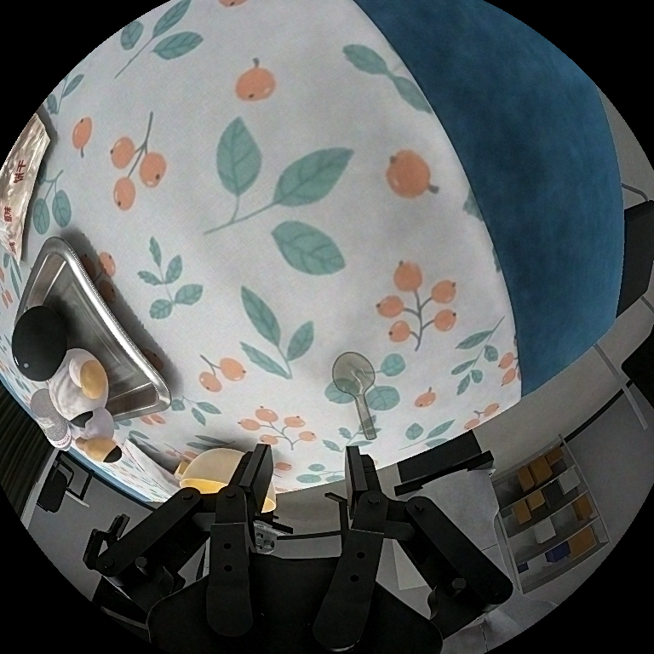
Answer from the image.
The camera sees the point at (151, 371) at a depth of 16.2 cm.
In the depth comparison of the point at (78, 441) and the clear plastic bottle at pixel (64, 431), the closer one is the point at (78, 441).
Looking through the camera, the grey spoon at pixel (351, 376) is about 19.2 cm away.
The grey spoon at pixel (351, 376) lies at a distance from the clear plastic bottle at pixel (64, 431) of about 51.3 cm.
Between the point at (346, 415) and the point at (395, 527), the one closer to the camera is the point at (395, 527).
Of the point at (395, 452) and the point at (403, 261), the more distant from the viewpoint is the point at (395, 452).
